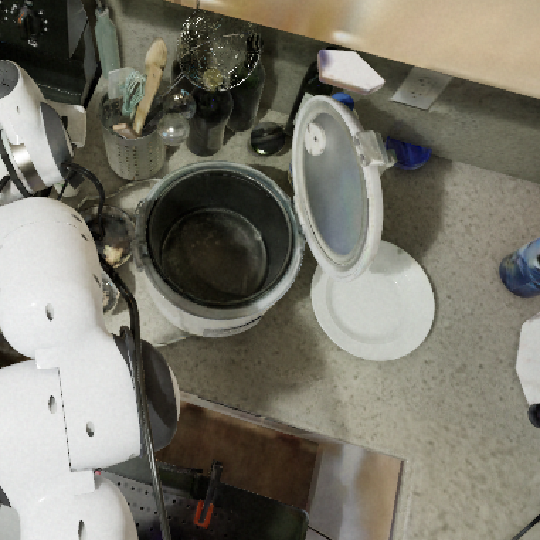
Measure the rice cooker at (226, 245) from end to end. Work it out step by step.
True size ≈ 23.8 cm
Edges: (168, 187), (271, 290)
Size in pixels = sqrt((271 - 168)^2 + (290 - 187)^2) = 146 px
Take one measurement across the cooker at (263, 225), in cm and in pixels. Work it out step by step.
True size ≈ 42.1 cm
Edges: (147, 287), (396, 155)
Size in pixels = sqrt((396 - 147)^2 + (287 - 155)^2) = 282 px
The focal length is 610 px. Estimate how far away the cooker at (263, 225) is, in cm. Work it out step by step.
Depth = focal length * true size / size in pixels = 610 * 42.1 / 282 = 91.1 cm
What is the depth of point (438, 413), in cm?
110.3
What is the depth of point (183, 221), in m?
1.139
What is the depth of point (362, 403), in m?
1.105
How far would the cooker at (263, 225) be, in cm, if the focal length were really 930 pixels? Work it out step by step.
Depth = focal length * true size / size in pixels = 930 * 42.1 / 282 = 138.8 cm
